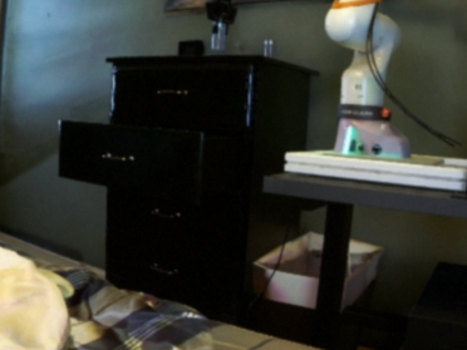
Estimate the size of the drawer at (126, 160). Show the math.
Physical span ≈ 62.5 cm
Opposite edges: (59, 154), (242, 171)
Apparent span = √((242 - 59)² + (171 - 154)²) = 184 px
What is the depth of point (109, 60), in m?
1.865
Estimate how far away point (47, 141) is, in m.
2.857
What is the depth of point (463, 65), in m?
1.626
